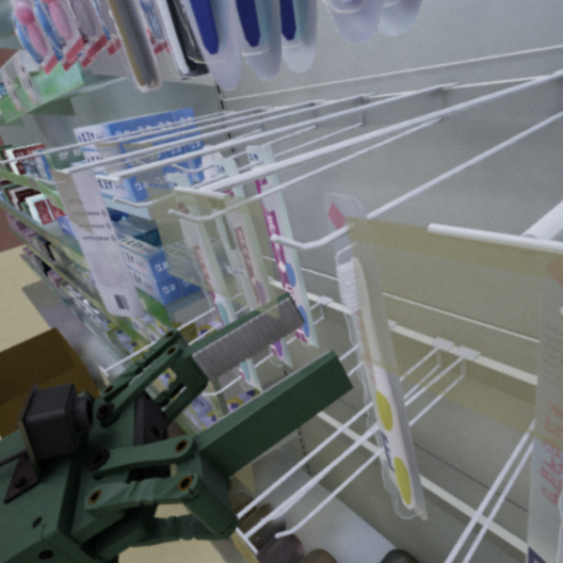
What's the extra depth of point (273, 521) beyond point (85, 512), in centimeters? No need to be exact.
It's 83 cm farther away.
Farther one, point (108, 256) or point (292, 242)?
I think point (108, 256).
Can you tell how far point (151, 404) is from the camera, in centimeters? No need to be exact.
Point (151, 404) sits about 23 cm away.
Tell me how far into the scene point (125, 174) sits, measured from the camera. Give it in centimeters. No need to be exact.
Roughly 23 cm from the viewpoint.
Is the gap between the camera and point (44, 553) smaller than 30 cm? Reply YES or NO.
YES
